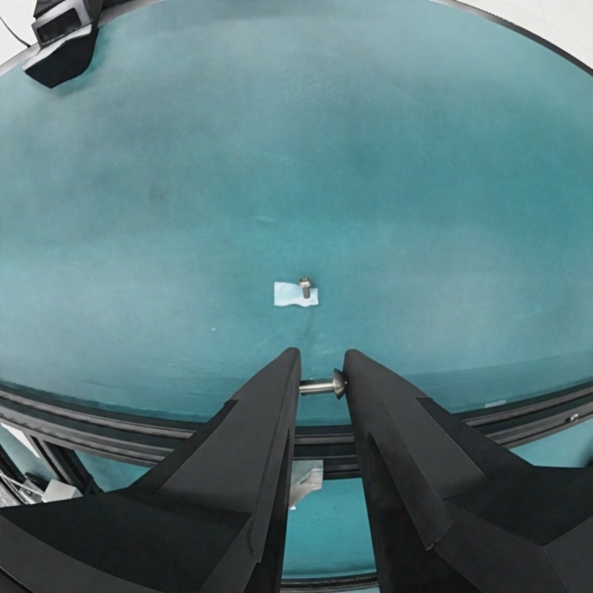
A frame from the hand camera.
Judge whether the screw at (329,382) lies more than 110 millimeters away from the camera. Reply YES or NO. NO.
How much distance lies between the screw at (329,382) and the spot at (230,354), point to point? Approximately 7.0 centimeters.
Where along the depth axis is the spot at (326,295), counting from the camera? Approximately 12.5 centimeters.
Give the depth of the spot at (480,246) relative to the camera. Approximately 11.7 centimeters.
